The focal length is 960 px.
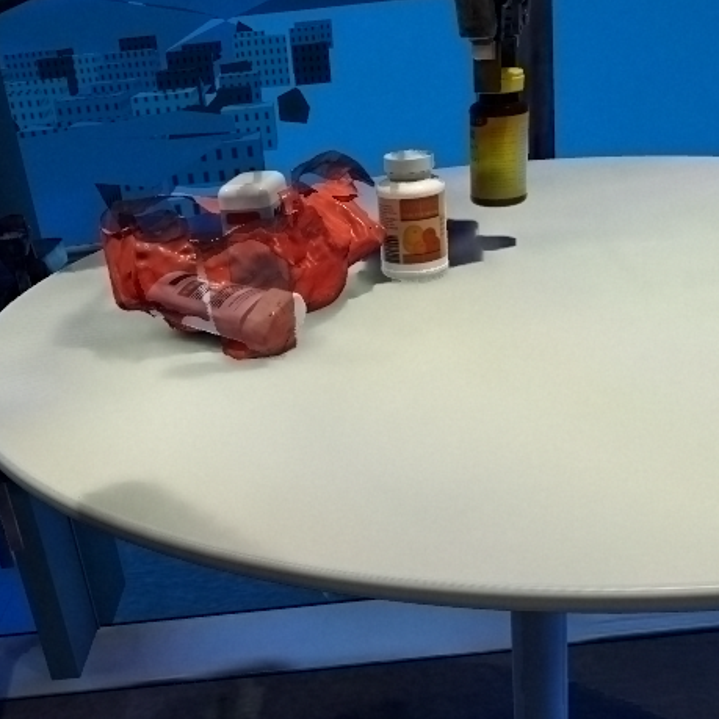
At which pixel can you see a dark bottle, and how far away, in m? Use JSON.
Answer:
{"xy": [502, 118], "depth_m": 0.810}

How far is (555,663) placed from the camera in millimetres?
914

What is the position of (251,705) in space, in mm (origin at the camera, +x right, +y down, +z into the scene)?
(-217, 696, 1877)

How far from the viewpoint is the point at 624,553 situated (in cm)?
40.3

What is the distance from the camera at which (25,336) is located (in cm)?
74.5

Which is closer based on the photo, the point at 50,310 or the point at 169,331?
the point at 169,331

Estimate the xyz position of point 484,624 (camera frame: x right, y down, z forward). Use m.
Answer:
(0.270, 0.570, 2.040)

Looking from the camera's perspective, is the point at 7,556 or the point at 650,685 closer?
the point at 7,556

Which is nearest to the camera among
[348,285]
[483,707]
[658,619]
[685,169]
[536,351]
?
[536,351]

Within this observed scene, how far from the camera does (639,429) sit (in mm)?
509

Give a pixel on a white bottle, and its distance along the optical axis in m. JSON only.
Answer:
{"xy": [412, 210], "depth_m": 0.768}

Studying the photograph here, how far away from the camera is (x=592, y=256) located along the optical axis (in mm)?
810

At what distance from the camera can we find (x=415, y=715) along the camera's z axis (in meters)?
1.807

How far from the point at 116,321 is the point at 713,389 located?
1.464 feet

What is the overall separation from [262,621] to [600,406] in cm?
172.4

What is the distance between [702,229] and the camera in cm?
85.6

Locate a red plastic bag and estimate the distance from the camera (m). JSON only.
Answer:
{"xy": [312, 257], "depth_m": 0.695}

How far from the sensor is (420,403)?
564 millimetres

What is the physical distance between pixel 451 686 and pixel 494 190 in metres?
1.312

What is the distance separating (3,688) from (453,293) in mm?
1673
